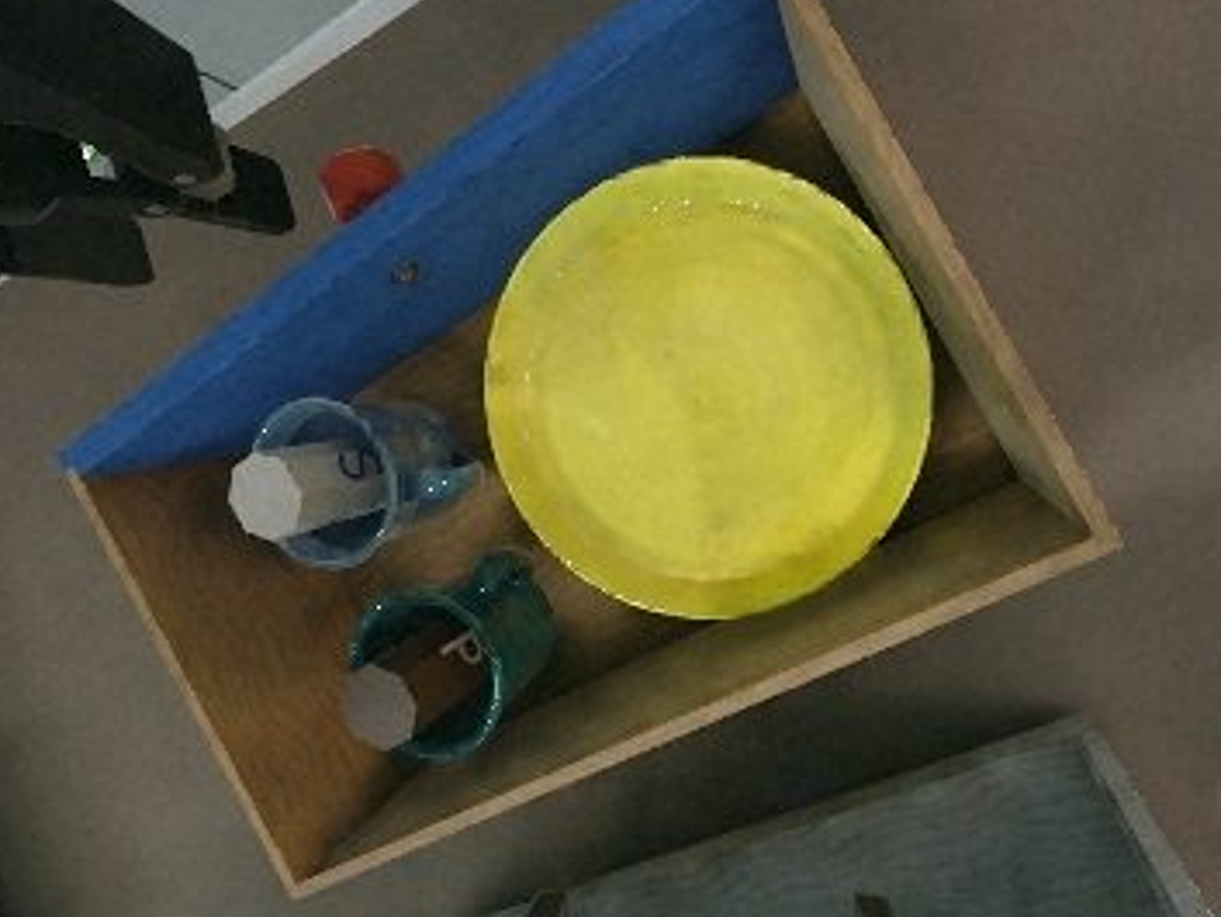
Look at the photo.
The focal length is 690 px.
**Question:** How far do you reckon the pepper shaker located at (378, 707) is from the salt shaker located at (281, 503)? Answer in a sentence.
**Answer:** The estimated distance from the salt shaker located at (281, 503) to the pepper shaker located at (378, 707) is 9.0cm.

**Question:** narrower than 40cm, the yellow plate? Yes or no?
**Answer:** Yes.

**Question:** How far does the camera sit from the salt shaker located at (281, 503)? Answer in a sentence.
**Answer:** As far as I can tell, the salt shaker located at (281, 503) is 27.6cm from the camera.

